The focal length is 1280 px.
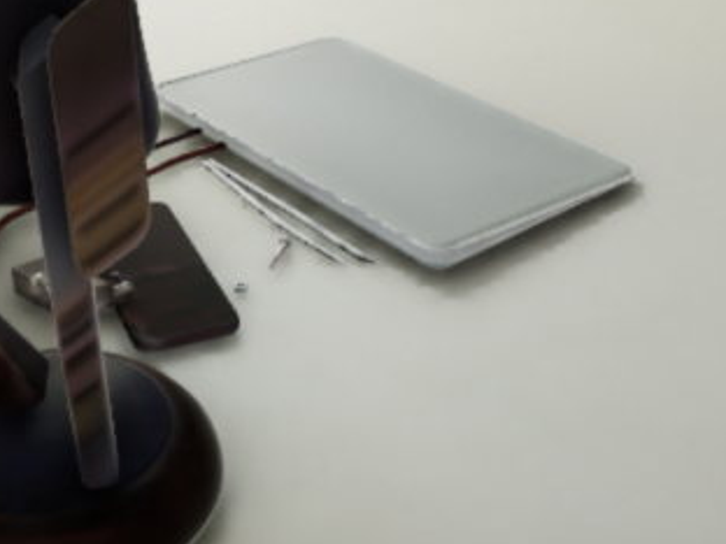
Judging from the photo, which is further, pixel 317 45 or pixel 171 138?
pixel 317 45

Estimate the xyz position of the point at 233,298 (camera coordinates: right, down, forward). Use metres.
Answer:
(-0.051, 0.010, 0.499)

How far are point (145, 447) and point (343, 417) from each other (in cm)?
8.0

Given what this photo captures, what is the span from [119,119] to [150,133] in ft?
0.143

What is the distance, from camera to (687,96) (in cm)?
65.3

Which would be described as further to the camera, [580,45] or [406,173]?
[580,45]

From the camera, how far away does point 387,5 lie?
757 millimetres

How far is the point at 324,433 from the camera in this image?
1.416 feet

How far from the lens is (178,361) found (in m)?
0.464

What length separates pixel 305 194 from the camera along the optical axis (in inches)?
22.28

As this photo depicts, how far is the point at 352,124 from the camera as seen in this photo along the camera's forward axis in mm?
606

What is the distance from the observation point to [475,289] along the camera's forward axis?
50.6 centimetres

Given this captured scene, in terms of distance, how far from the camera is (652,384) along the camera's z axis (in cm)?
45.7

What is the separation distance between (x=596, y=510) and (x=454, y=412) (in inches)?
2.45

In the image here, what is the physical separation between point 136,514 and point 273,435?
74 mm

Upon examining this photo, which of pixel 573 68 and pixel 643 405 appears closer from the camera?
pixel 643 405

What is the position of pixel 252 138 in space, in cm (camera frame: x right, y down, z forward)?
(-5.1, -6.2, 58.8)
